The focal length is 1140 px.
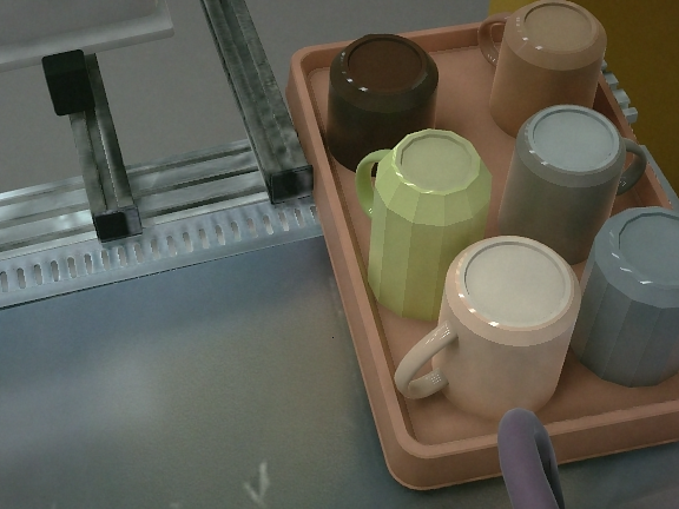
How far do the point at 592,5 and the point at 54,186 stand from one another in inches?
32.28

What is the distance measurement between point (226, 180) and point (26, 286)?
0.161 m

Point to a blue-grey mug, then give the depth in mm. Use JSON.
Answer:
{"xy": [666, 258], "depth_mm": 644}

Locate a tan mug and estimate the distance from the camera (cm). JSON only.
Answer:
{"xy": [533, 75], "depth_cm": 77.4}

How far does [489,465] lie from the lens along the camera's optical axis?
0.670m

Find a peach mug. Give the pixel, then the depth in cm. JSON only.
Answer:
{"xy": [475, 357], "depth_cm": 63.9}

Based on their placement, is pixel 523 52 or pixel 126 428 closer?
pixel 126 428

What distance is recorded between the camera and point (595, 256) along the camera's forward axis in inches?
25.69

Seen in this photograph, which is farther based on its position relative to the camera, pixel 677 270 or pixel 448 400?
pixel 448 400

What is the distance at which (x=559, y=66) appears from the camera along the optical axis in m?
0.763

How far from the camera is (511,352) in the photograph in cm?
62.4

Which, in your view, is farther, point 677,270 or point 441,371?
point 441,371

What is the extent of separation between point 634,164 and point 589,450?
0.668 feet

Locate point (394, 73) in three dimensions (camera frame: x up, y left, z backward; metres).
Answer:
(0.121, -0.037, -0.761)

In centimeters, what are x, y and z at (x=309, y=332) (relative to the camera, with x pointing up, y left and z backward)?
(-5.1, 2.0, -74.6)

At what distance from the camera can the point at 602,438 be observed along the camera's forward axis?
2.217ft

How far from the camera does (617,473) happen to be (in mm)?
685

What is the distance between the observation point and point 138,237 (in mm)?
799

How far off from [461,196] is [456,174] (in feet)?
0.047

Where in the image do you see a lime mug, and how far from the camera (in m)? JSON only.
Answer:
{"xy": [403, 269], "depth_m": 0.688}

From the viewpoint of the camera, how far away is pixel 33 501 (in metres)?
0.673
